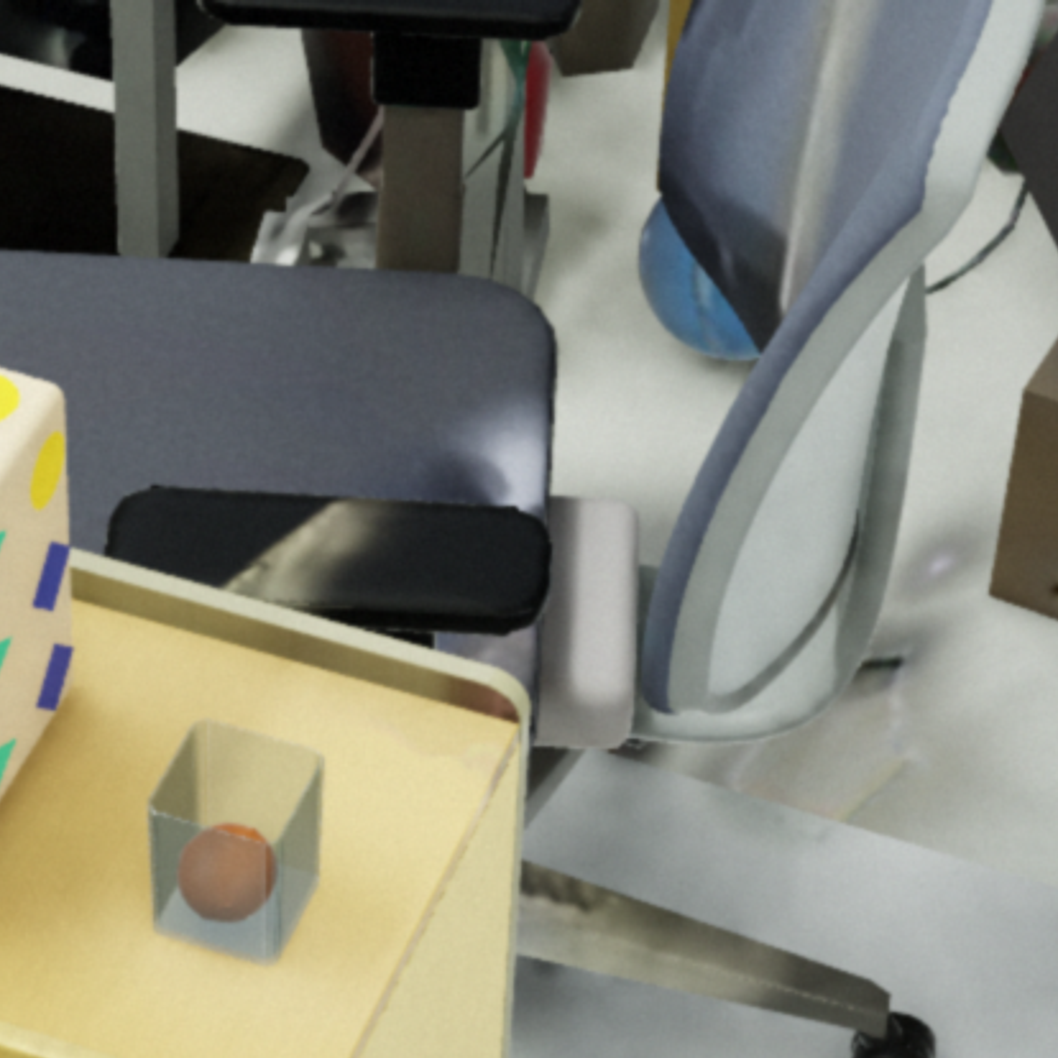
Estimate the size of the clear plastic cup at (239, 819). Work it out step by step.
Real size ≈ 9.5 cm
Edge pixels: (203, 948), (264, 733)
Apparent size = √((264 − 203)² + (948 − 733)²) = 223 px
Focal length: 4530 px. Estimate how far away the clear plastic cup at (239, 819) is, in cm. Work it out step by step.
Distance from the camera = focal length × real size / apparent size = 4530 × 9.5 / 223 = 193.0 cm
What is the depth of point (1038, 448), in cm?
341.6
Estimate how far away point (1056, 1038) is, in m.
3.214
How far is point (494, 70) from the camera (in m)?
3.461
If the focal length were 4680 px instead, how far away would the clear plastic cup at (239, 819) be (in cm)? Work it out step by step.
Distance from the camera = focal length × real size / apparent size = 4680 × 9.5 / 223 = 199.4 cm
